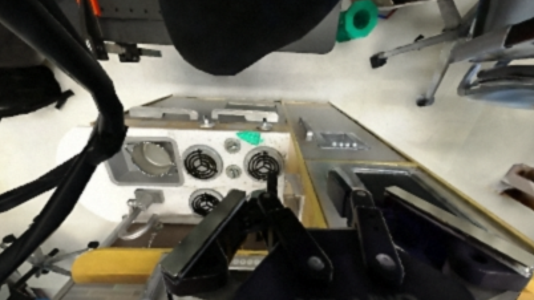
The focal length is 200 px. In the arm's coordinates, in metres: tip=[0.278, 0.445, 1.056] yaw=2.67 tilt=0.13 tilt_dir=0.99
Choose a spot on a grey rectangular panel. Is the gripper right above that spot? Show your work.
Grey rectangular panel: pixel (316, 141)
Where the gripper would land: (273, 78)
Error right in the picture ~ 0.109 m
Error up in the picture ~ -0.117 m
Picture right, in the arm's axes = (cos(yaw), sin(yaw)) = (cos(2.67), sin(2.67)) = (-0.891, 0.454)
Picture up, in the arm's axes = (-sin(yaw), cos(yaw)) = (-0.454, -0.891)
Move = error right * picture right + error up * picture up = 0.109 * (-0.891, 0.454) + (-0.117) * (-0.454, -0.891) = (-0.044, 0.154) m
New position = tip + move = (0.278, 0.445) + (-0.044, 0.154) = (0.234, 0.599) m
Length of the move = sqrt((-0.044)**2 + 0.154**2) = 0.160 m
Lined up (within 0.02 m)? 0.160 >= 0.02, so no
